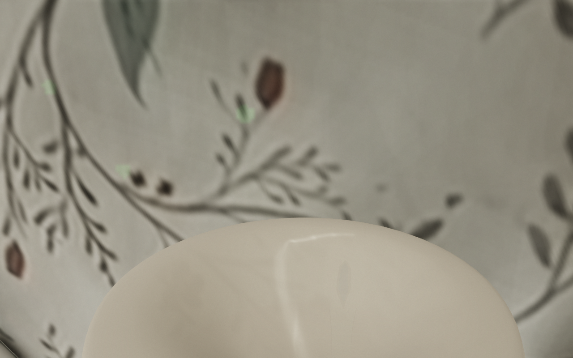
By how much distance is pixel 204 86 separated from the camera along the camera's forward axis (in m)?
0.096

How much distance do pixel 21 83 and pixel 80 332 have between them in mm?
63

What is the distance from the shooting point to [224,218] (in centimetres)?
10.3

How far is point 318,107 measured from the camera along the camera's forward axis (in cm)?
9.0

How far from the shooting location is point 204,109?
0.319ft

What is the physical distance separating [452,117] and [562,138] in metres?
0.017

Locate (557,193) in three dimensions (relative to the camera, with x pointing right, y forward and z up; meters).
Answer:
(0.044, 0.081, -0.002)

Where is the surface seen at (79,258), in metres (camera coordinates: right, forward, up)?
(-0.050, 0.120, -0.019)

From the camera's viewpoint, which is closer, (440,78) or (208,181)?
(440,78)

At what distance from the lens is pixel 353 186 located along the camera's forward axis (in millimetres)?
92

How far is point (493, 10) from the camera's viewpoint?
76 mm

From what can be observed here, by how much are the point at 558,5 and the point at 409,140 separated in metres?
0.029

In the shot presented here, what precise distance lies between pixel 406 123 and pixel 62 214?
0.267 feet

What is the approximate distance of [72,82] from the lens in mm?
105

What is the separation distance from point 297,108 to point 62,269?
0.074m

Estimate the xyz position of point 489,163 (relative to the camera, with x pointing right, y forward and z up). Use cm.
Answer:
(3.3, 8.3, 0.3)

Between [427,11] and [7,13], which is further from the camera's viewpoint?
[7,13]

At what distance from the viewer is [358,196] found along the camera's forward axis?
0.092m

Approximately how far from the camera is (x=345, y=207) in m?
0.094
